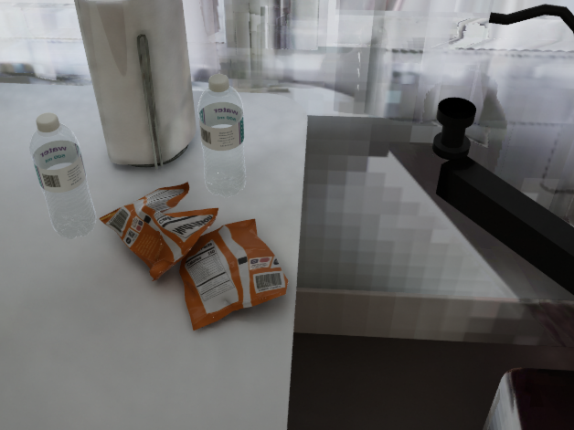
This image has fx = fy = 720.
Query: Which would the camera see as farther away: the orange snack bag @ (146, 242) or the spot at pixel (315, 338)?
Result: The spot at pixel (315, 338) is farther.
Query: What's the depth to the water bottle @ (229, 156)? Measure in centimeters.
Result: Close to 104.1 cm.
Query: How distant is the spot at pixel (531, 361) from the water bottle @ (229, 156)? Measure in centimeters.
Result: It comes to 115.2 cm.
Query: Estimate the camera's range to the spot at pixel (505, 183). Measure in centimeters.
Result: 46.7 cm or so.
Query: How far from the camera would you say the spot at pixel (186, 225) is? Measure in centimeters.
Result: 97.6 cm from the camera.
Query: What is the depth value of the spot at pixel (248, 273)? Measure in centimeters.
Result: The depth is 94.8 cm.
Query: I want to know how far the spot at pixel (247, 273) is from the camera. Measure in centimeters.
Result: Estimated at 94.8 cm.
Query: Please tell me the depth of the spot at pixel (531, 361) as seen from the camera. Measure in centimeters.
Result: Maybe 184.1 cm.
